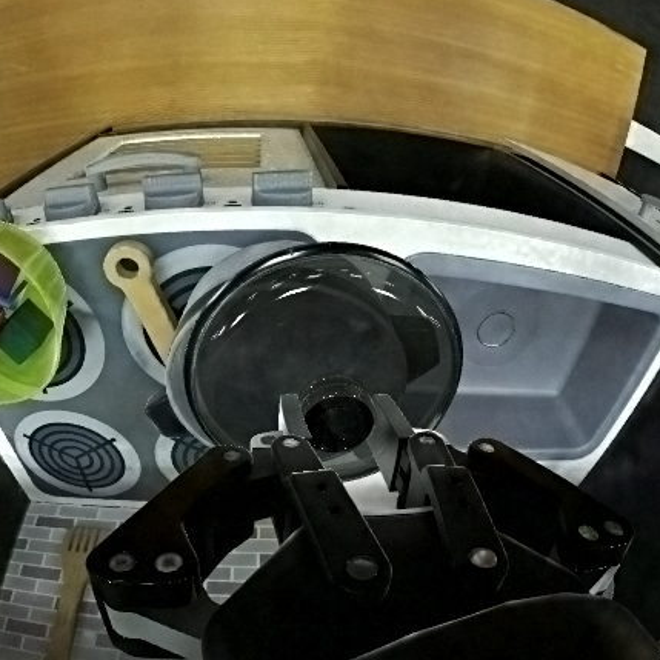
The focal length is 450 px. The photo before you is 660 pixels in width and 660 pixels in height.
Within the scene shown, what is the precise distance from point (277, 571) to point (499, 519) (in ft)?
0.276

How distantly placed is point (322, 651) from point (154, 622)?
0.034m

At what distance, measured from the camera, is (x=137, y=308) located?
0.787ft

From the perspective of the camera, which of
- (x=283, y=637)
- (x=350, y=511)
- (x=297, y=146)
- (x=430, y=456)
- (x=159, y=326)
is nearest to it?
(x=283, y=637)

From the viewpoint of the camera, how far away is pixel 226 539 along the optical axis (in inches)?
4.39

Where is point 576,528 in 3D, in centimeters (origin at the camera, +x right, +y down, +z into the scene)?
(6.4, 4.4, 9.2)

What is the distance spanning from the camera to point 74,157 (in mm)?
447

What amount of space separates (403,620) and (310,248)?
0.411 feet

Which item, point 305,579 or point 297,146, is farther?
point 297,146

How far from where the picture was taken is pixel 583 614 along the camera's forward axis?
39mm

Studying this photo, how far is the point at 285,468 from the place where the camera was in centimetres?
11.0

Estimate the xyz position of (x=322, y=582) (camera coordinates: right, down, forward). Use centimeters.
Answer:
(0.0, 4.7, 7.4)

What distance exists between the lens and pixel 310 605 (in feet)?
0.223

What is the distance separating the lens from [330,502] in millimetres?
91

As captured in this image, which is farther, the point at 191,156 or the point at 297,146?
the point at 297,146

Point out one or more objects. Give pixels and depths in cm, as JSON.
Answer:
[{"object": "wooden utensil", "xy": [154, 314], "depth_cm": 24.4}, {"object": "wooden spatula", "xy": [76, 545], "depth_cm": 31.6}]

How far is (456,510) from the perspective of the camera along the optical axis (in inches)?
3.59
